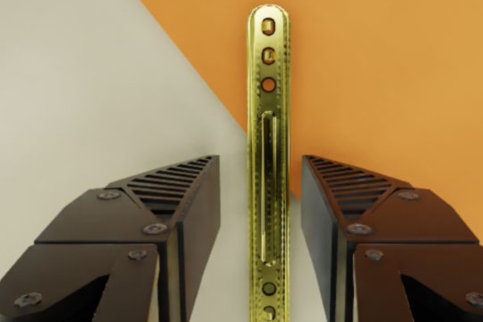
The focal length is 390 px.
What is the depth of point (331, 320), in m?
0.084
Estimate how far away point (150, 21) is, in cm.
14.9
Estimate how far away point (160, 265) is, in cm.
7.1
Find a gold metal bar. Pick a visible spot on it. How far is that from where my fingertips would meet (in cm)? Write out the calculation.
Where the fingertips would meet: pixel (260, 191), depth ≈ 14.6 cm
Gold metal bar: pixel (266, 257), depth ≈ 15.7 cm
Ahead = object depth - fingertip depth = 15.7 - 14.6 = 1.1 cm
Right of the fingertips ≈ 0.2 cm
Down from the fingertips ≈ 2.8 cm
Distance = √(ahead² + right² + down²) = √(1.1² + 0.2² + 2.8²) = 3.0 cm
